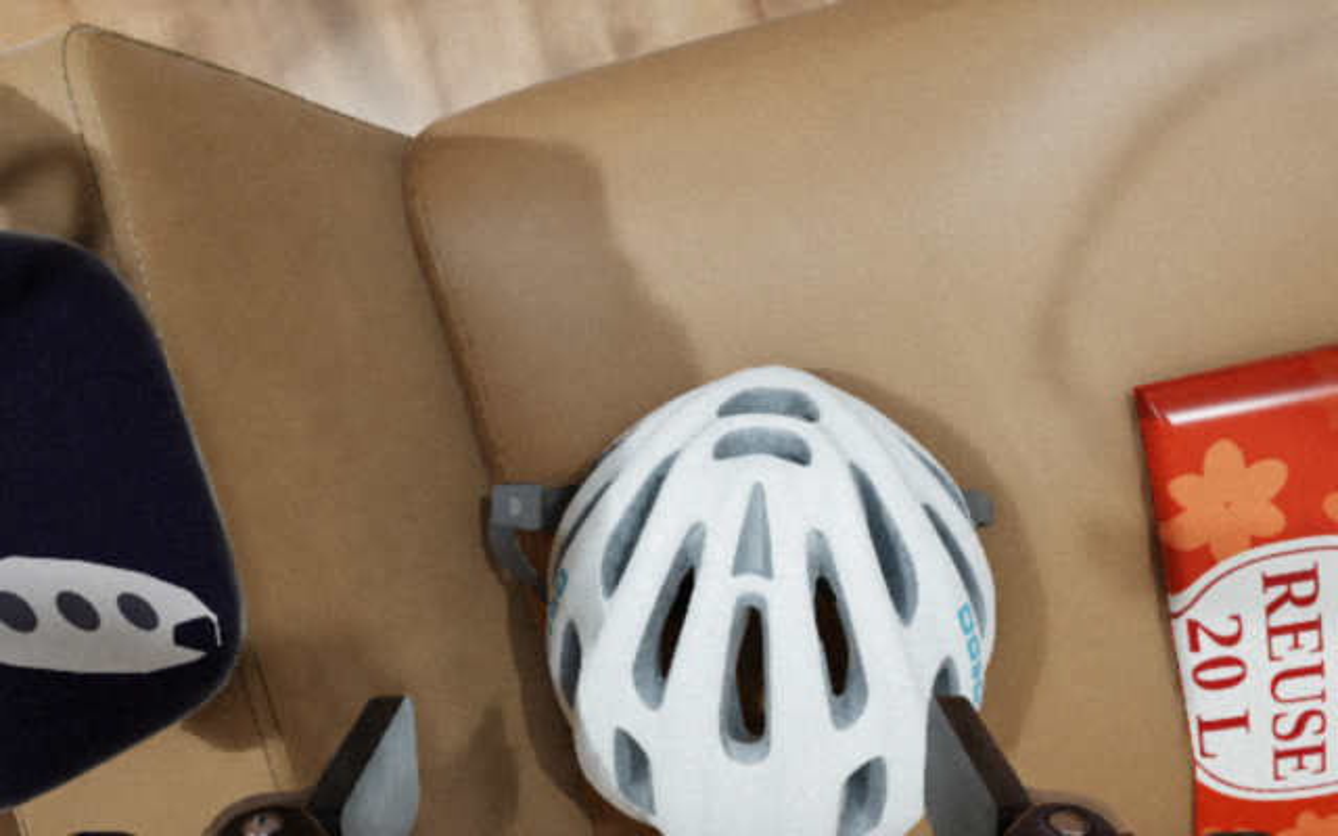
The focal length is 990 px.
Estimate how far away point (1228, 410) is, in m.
0.469
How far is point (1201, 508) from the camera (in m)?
0.477
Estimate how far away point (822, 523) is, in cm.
39.6
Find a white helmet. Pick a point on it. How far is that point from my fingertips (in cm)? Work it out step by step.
Where the fingertips would meet: pixel (666, 716), depth ≈ 18.0 cm
White helmet: pixel (847, 504), depth ≈ 39.5 cm
Ahead = object depth − fingertip depth = 39.5 − 18.0 = 21.5 cm
Right of the fingertips ≈ 7.1 cm
Down from the fingertips ≈ -2.0 cm
Total distance = √(ahead² + right² + down²) = √(21.5² + 7.1² + (-2.0)²) = 22.7 cm
